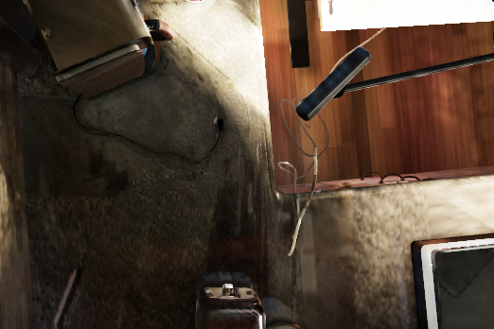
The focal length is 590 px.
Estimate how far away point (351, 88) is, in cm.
121.8
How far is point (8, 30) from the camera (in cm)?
123.3
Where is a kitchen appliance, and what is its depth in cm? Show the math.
Pixel: (102, 11)
Edge pixels: (46, 50), (139, 9)
Size in pixels = sqrt((139 - 46)^2 + (50 - 9)^2) = 102 px
Actual size: about 20.3 cm
Distance = focal length * actual size / size in pixels = 590 * 20.3 / 102 = 117.4 cm
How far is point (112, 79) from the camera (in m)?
1.38
